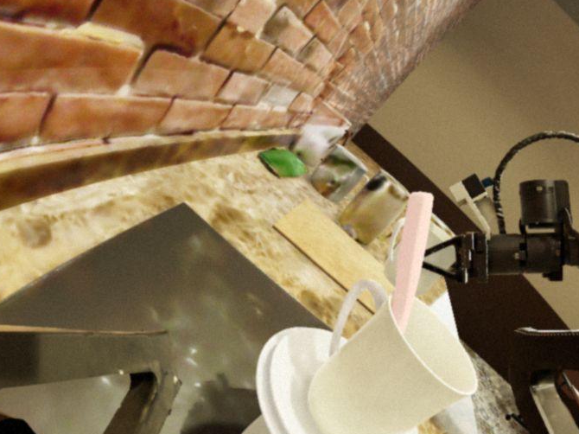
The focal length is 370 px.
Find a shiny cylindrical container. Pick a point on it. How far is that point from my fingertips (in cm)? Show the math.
Where the fingertips would meet: pixel (344, 361), depth ≈ 8.9 cm
Shiny cylindrical container: pixel (348, 167), depth ≈ 104.5 cm
Forward = object depth − fingertip depth = 104.5 − 8.9 = 95.6 cm
Right of the fingertips ≈ 3.8 cm
Down from the fingertips ≈ -29.1 cm
Distance = √(forward² + right² + down²) = √(95.6² + 3.8² + (-29.1)²) = 100.0 cm
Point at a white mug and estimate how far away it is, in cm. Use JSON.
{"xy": [378, 374], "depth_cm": 21.2}
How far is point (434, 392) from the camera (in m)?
0.200
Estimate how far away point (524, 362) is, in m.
0.079
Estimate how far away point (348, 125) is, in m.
1.187
